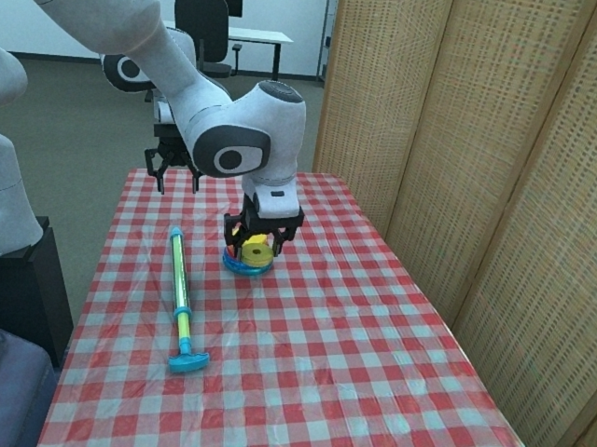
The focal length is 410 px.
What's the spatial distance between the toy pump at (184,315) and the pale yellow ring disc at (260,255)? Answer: 179 mm.
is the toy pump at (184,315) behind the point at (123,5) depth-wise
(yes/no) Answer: Yes.
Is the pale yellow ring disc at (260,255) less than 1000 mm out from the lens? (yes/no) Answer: Yes.
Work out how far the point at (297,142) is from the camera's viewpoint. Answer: 610 mm.
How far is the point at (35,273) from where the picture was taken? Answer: 879 mm.
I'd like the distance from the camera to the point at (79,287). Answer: 1811 mm.
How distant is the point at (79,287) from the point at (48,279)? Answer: 959 mm.
